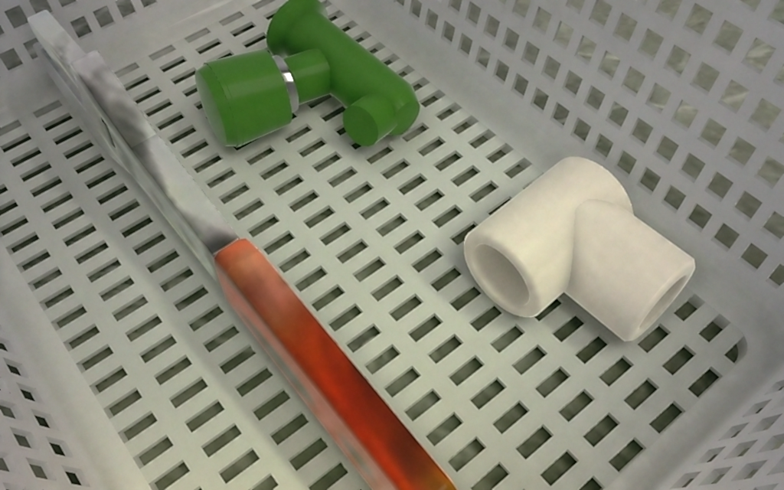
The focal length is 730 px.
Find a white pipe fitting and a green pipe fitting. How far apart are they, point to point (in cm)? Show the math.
White pipe fitting: at (532, 240), depth ≈ 22.0 cm
Green pipe fitting: at (346, 73), depth ≈ 28.3 cm
Offset in the image plane ≈ 8.9 cm
Depth offset = 28.3 - 22.0 = 6.3 cm
Total distance = sqrt(offset in the image plane^2 + depth offset^2) = sqrt(8.9^2 + 6.3^2) = 10.9 cm
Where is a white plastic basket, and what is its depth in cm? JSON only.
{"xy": [758, 298], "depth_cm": 23.7}
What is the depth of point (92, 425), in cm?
22.5
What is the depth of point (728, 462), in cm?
18.3
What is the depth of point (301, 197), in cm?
27.6
